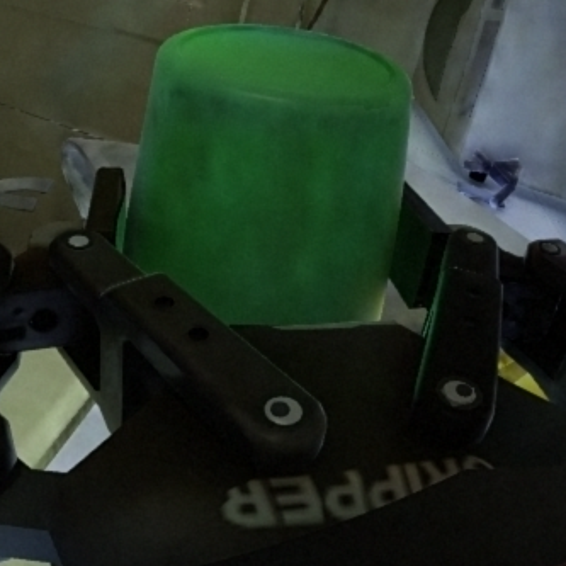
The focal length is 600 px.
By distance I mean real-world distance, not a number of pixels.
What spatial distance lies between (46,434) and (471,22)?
72.3 cm

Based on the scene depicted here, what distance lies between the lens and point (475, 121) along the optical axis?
63.9 centimetres

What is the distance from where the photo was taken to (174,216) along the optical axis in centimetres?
12.1

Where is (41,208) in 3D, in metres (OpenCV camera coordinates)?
(-0.607, -0.179, 1.413)

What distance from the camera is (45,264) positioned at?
0.111m

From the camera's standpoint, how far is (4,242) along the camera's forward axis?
148.4 cm

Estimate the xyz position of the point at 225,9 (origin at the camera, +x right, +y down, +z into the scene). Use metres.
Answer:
(-0.104, -0.549, 1.114)

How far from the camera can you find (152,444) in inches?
3.00

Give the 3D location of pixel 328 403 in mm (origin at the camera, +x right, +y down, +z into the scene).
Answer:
(7, 18, 87)

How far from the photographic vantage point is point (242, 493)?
7.1 cm

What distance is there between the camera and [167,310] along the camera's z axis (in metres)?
0.089

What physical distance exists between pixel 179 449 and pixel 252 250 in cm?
5.1

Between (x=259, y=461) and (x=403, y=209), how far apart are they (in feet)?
0.306

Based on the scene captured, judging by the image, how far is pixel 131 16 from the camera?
1.146 metres

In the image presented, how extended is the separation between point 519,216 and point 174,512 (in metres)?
0.627

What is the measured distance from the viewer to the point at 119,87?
48.62 inches
